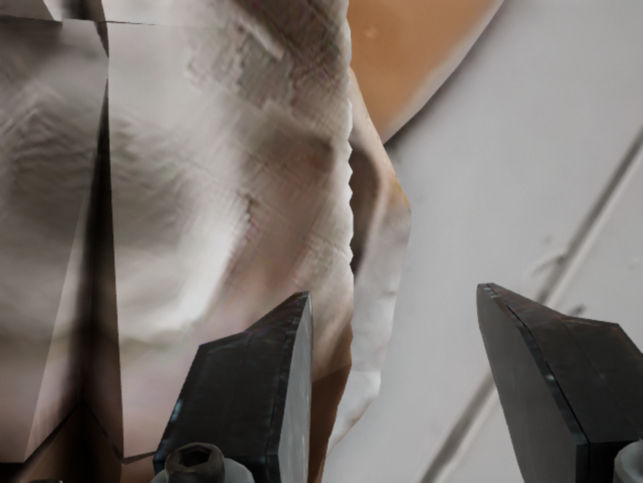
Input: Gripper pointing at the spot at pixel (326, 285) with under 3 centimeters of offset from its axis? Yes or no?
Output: yes
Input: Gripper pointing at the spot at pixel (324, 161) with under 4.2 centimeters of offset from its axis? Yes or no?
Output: yes
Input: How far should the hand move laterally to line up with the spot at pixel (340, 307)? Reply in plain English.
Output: Roughly 0.9 centimeters left for the spot at pixel (340, 307).
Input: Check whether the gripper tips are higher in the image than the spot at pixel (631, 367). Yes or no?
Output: Yes.
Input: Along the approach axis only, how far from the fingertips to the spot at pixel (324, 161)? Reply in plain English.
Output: 1.4 centimeters forward.
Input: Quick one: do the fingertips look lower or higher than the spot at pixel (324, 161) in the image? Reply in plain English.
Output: In the image, the fingertips appear lower than the spot at pixel (324, 161).
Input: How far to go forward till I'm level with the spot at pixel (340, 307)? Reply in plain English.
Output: Something like 1.7 centimeters.
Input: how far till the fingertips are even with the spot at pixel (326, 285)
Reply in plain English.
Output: Roughly 1.3 centimeters.
